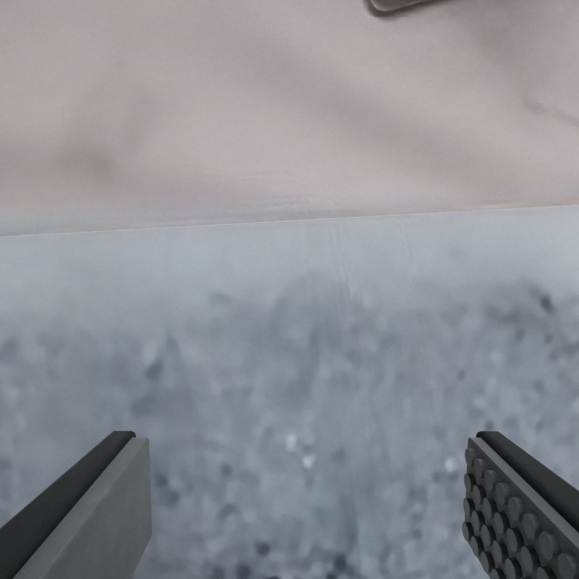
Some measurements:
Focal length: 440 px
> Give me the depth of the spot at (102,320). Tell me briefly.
The spot at (102,320) appears at a camera distance of 15 centimeters.
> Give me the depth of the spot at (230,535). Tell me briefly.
The spot at (230,535) appears at a camera distance of 15 centimeters.
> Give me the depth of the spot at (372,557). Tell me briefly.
The spot at (372,557) appears at a camera distance of 15 centimeters.
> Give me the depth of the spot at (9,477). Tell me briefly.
The spot at (9,477) appears at a camera distance of 15 centimeters.
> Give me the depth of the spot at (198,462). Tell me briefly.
The spot at (198,462) appears at a camera distance of 15 centimeters.
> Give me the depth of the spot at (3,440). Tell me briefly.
The spot at (3,440) appears at a camera distance of 15 centimeters.
